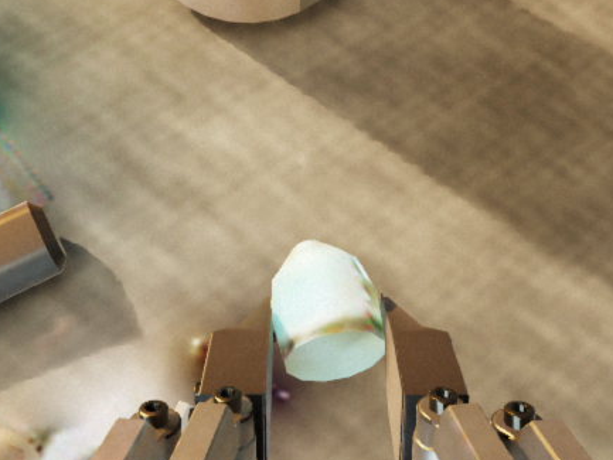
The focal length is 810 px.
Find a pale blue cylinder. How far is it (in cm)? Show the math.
Pixel: (322, 326)
Edges: (311, 240), (339, 379)
Apparent size = sqrt((339 - 311)^2 + (379 - 240)^2) = 142 px
Physical size: about 3.5 cm
Depth = focal length * physical size / apparent size = 810 * 3.5 / 142 = 20.0 cm
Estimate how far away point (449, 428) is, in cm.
13.3
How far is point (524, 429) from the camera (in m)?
0.13
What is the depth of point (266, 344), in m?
0.17
